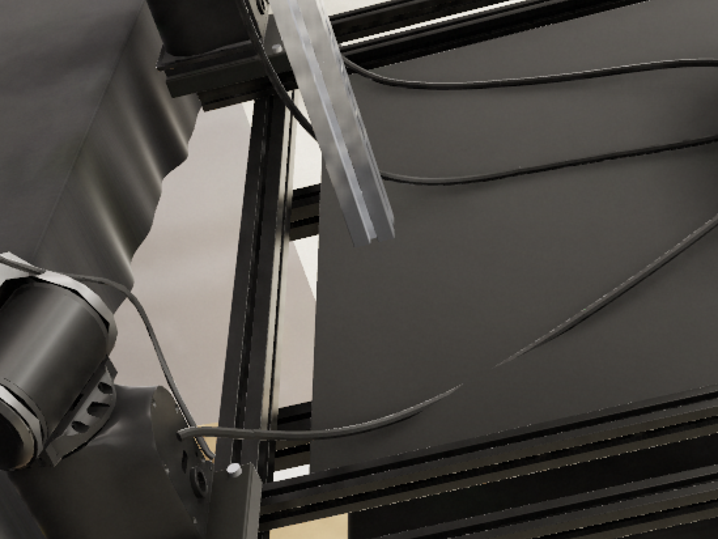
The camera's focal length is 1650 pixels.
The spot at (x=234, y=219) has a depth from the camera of 1987 mm.
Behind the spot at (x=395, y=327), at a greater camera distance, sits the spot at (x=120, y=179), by 266 mm.
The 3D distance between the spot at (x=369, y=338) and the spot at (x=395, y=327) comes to 19 mm.
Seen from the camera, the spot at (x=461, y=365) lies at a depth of 1044 mm.
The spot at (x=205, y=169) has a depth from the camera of 1949 mm.
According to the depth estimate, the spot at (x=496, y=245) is 1141 mm from the camera.
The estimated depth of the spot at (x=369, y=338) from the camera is 1095 mm.
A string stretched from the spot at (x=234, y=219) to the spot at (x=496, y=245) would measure 881 mm.
